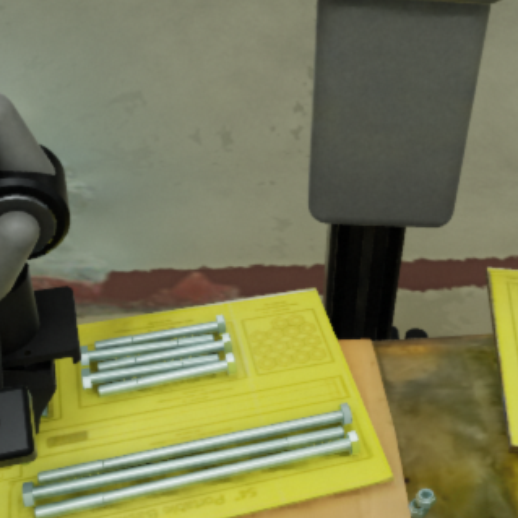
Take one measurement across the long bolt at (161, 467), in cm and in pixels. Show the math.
Physical size ≈ 22.6 cm
Edge pixels: (23, 496), (343, 431)
Size in pixels = sqrt((343 - 23)^2 + (496 - 431)^2) = 327 px
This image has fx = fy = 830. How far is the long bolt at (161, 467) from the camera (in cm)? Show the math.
Depth = focal length * physical size / size in pixels = 830 * 22.6 / 327 = 57.4 cm
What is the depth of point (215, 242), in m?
1.987
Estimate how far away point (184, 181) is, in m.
2.180
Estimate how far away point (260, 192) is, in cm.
217.1
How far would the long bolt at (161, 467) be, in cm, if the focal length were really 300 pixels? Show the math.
Depth = focal length * physical size / size in pixels = 300 * 22.6 / 327 = 20.7 cm
